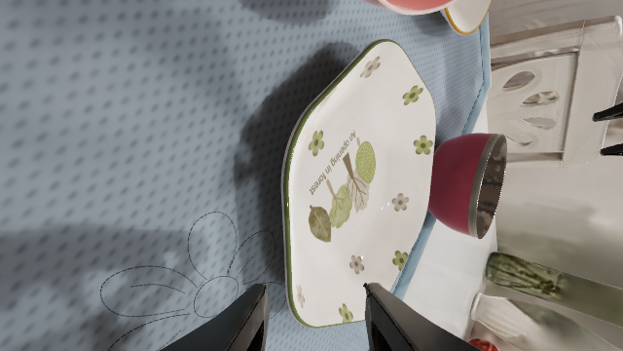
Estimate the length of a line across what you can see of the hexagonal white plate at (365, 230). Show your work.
Real size ≈ 17.8 cm
Opposite edges: (341, 324), (369, 43)
Size in the image = √((369 − 341)² + (324 − 43)²) = 282 px
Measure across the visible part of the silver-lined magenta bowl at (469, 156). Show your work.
Real size ≈ 10.8 cm
Opposite edges: (461, 232), (472, 133)
Size in the image = √((472 − 461)² + (232 − 133)²) = 100 px
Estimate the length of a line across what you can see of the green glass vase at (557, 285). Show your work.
Real size ≈ 8.0 cm
Opposite edges: (551, 303), (562, 271)
Size in the image = √((562 − 551)² + (303 − 271)²) = 34 px
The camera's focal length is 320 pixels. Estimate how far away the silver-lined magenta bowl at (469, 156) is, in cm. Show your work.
Distance from the camera = focal length × real size ÷ size in the image = 320 × 10.8 ÷ 100 = 34.6 cm
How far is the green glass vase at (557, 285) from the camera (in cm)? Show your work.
Distance from the camera = focal length × real size ÷ size in the image = 320 × 8.0 ÷ 34 = 75.3 cm
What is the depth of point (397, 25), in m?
0.265
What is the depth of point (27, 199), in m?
0.106
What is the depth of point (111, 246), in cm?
12.8
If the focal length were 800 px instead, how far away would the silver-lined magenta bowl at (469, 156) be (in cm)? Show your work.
Distance from the camera = focal length × real size ÷ size in the image = 800 × 10.8 ÷ 100 = 86.4 cm
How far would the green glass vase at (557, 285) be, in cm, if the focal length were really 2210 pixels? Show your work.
Distance from the camera = focal length × real size ÷ size in the image = 2210 × 8.0 ÷ 34 = 520.0 cm
